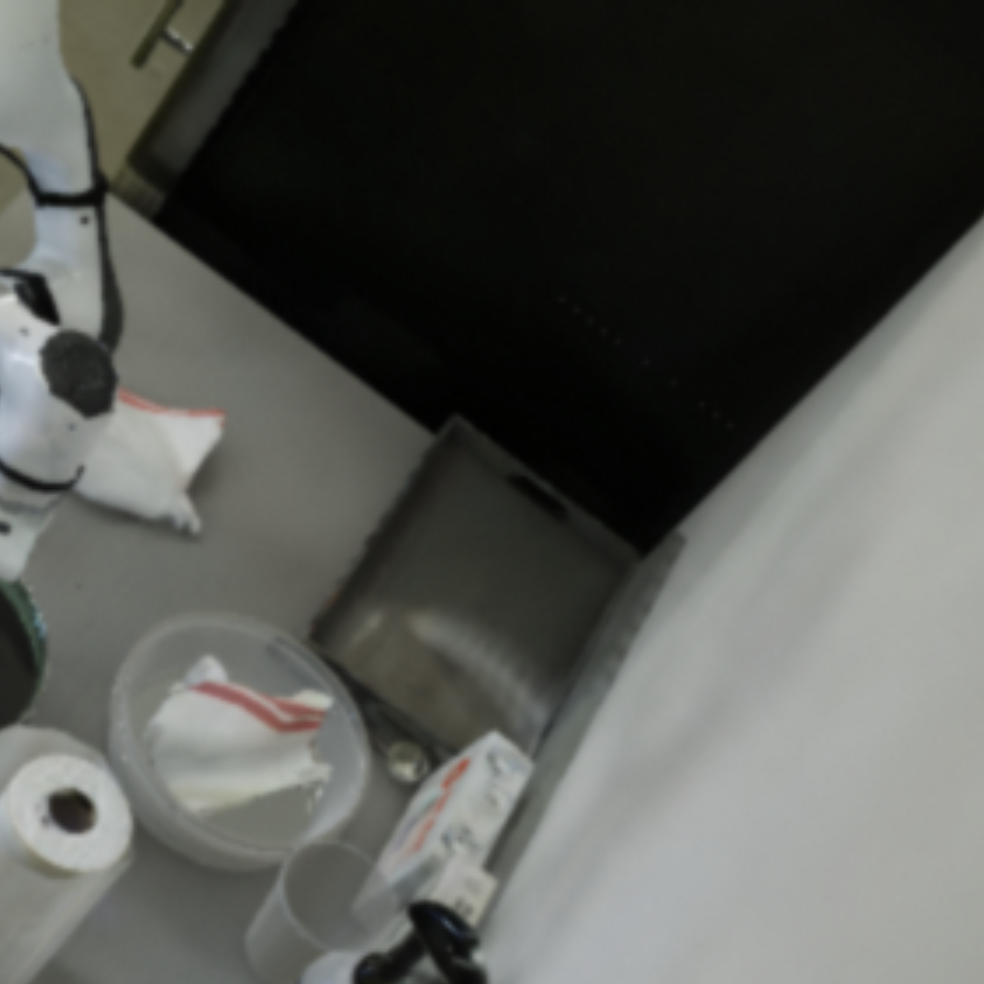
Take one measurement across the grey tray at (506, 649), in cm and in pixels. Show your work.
Real size: about 26.5 cm
Edge pixels: (367, 538), (577, 680)
Size in pixels = sqrt((577 - 367)^2 + (680 - 538)^2) = 254 px
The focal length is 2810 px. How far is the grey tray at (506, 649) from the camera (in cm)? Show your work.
Distance from the camera = focal length * real size / size in pixels = 2810 * 26.5 / 254 = 293.2 cm
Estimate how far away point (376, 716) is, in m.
2.81
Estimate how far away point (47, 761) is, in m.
2.25
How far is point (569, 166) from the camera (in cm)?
289.5
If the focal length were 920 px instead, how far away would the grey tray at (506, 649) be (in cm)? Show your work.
Distance from the camera = focal length * real size / size in pixels = 920 * 26.5 / 254 = 96.0 cm
